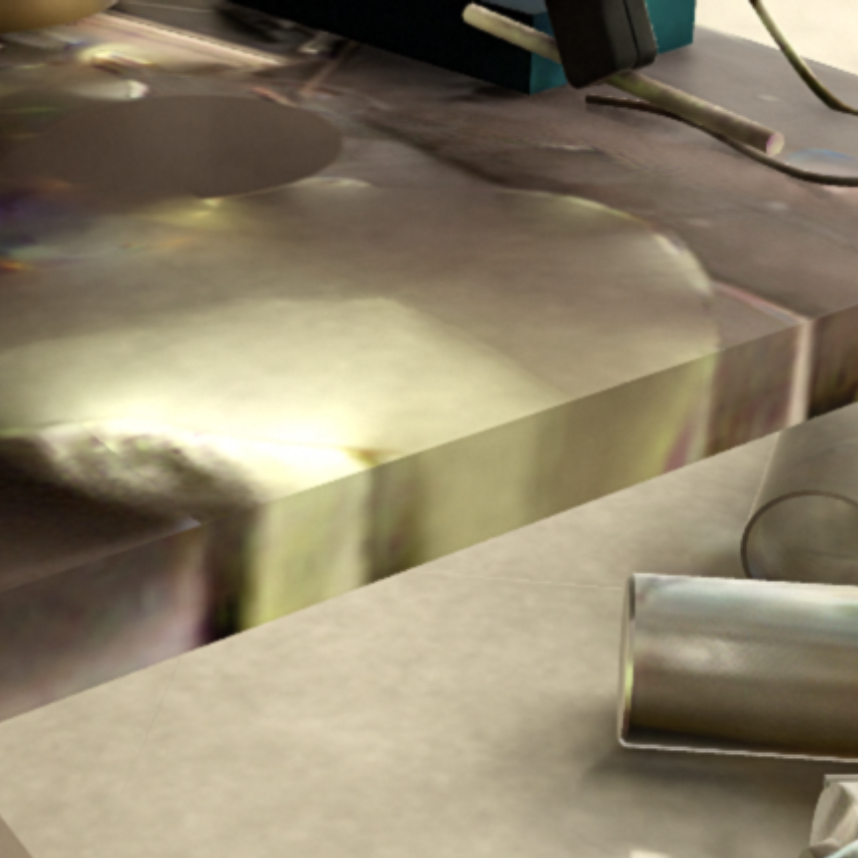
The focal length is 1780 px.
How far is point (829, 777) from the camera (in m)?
1.075
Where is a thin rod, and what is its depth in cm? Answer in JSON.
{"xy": [707, 110], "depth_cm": 40.6}
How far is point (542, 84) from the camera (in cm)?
48.8
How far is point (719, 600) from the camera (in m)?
1.308
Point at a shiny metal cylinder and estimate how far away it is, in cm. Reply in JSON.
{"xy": [853, 649], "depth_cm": 128.0}
